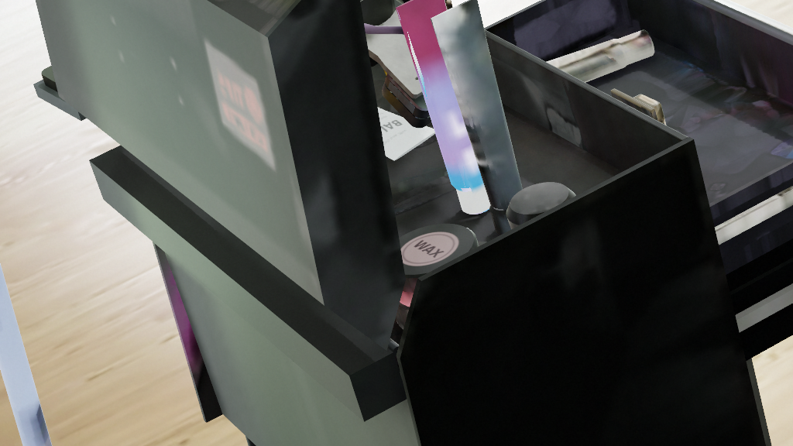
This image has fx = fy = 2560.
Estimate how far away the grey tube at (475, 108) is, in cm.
170.7
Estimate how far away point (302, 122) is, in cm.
147.8
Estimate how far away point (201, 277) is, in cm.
177.5
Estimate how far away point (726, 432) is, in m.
1.71
